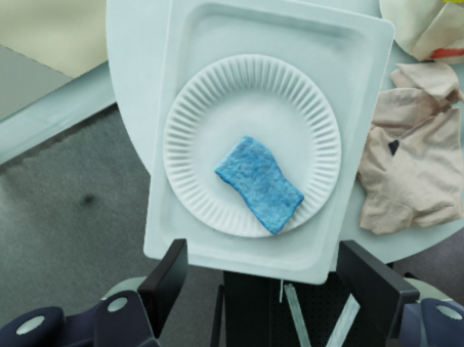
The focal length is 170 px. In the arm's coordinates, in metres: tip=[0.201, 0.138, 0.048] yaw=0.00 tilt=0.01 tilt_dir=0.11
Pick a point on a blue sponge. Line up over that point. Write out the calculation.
Blue sponge: at (259, 174)
Going straight down, the gripper lands at: (249, 200)
Offset right in the picture: about 0.012 m
Offset up in the picture: about 0.033 m
Picture right, in the arm's axes = (cos(yaw), sin(yaw)) = (cos(0.00), sin(0.00)) = (1.000, 0.000)
Picture up, in the arm's axes = (-sin(yaw), cos(yaw)) = (0.000, 1.000)
Move = offset right * picture right + offset up * picture up = 0.012 * (1.000, 0.000) + 0.033 * (0.000, 1.000) = (0.012, 0.033) m
Goal = tip + move = (0.201, 0.138) + (0.012, 0.033) = (0.213, 0.171) m
Length of the move = sqrt(0.012^2 + 0.033^2) = 0.035 m
Lined up to begin with (within 0.02 m)? 0.035 >= 0.02, so no
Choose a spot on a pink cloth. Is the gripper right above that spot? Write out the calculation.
Pink cloth: at (394, 161)
Going straight down, the gripper lands at: (249, 200)
Offset right in the picture: about 0.319 m
Offset up in the picture: about 0.043 m
Picture right, in the arm's axes = (cos(yaw), sin(yaw)) = (cos(0.00), sin(0.00)) = (1.000, 0.000)
Picture up, in the arm's axes = (-sin(yaw), cos(yaw)) = (0.000, 1.000)
Move = offset right * picture right + offset up * picture up = 0.319 * (1.000, 0.000) + 0.043 * (0.000, 1.000) = (0.319, 0.043) m
Goal = tip + move = (0.201, 0.138) + (0.319, 0.043) = (0.520, 0.181) m
Length of the move = sqrt(0.319^2 + 0.043^2) = 0.322 m
Lined up (within 0.02 m)? 0.322 >= 0.02, so no
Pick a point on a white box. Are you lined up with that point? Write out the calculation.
White box: at (259, 27)
Going straight down, the gripper lands at: (249, 200)
Offset right in the picture: about 0.011 m
Offset up in the picture: about 0.210 m
Picture right, in the arm's axes = (cos(yaw), sin(yaw)) = (cos(0.00), sin(0.00)) = (1.000, 0.000)
Picture up, in the arm's axes = (-sin(yaw), cos(yaw)) = (0.000, 1.000)
Move = offset right * picture right + offset up * picture up = 0.011 * (1.000, 0.000) + 0.210 * (0.000, 1.000) = (0.011, 0.210) m
Goal = tip + move = (0.201, 0.138) + (0.011, 0.210) = (0.212, 0.348) m
Length of the move = sqrt(0.011^2 + 0.210^2) = 0.210 m
Lined up (within 0.02 m)? 0.210 >= 0.02, so no
